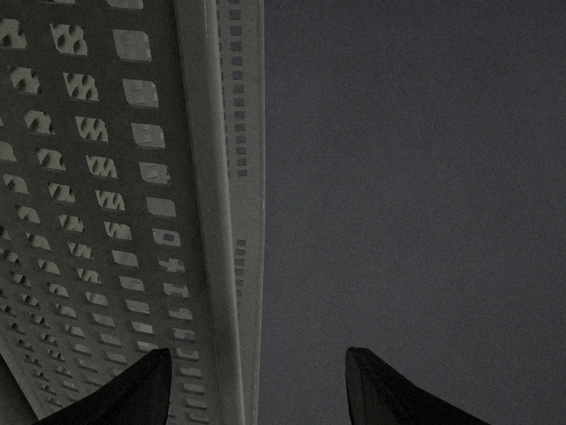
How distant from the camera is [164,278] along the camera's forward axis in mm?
146

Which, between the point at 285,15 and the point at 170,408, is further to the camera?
the point at 285,15

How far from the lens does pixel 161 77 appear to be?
106 millimetres

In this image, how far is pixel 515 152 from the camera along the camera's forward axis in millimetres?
561

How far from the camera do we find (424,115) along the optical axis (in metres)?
0.57

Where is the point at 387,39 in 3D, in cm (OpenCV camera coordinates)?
(12.5, -20.7, 60.9)

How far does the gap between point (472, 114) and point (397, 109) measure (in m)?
0.09

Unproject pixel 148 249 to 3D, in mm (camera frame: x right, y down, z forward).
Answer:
(-37, 10, 139)

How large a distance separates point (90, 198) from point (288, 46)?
1.681 feet

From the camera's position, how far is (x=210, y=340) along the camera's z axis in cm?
16.1

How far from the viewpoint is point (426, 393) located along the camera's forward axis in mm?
100

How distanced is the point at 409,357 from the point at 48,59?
45.2 cm

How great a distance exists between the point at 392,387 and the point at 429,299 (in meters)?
0.42

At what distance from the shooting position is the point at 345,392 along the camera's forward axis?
1.569 feet

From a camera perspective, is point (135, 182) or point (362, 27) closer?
point (135, 182)

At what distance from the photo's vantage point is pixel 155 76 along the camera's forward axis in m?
0.11
